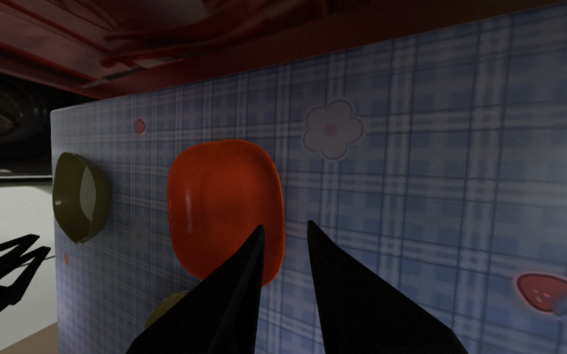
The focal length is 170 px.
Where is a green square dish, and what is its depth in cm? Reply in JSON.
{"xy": [73, 198], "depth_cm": 33.2}
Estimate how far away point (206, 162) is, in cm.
20.3
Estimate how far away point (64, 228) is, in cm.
30.6
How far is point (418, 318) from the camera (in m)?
0.040
